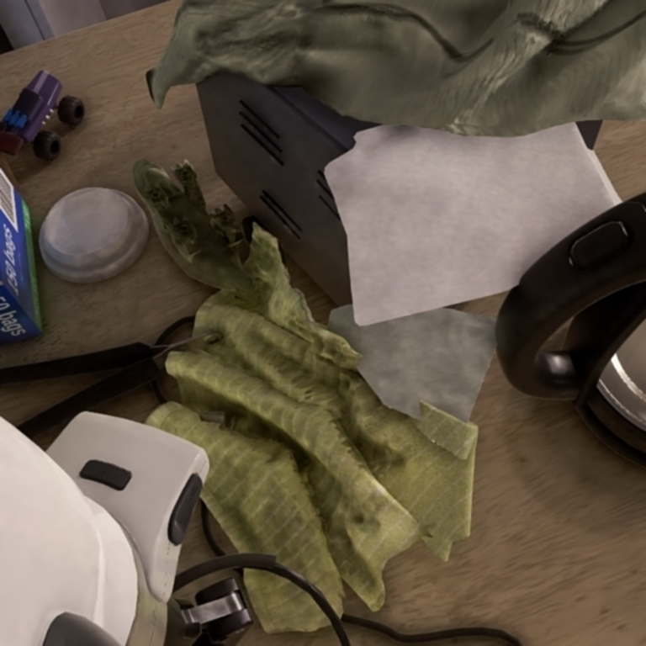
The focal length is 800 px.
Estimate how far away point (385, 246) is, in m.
0.41
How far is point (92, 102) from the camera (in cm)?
75.2
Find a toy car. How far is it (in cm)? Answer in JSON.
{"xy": [44, 85], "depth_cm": 71.0}
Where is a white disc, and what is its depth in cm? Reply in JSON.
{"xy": [103, 232], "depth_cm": 64.5}
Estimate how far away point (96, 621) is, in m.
0.25
